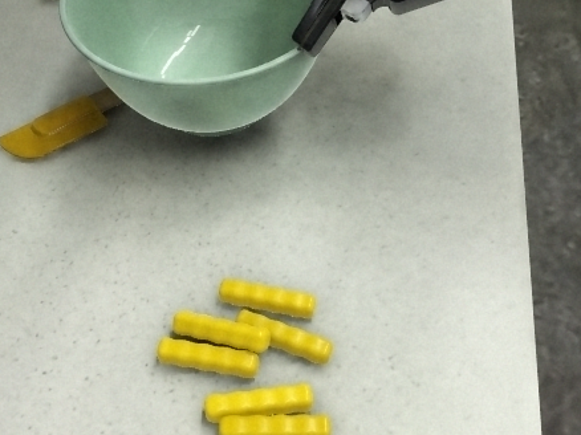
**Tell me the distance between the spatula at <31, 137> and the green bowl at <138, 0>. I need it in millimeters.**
117mm

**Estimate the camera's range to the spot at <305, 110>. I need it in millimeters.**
503mm

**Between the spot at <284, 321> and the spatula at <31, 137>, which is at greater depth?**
the spatula at <31, 137>

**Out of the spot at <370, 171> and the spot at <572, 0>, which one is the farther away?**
the spot at <572, 0>

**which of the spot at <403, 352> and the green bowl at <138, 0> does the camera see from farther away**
the green bowl at <138, 0>

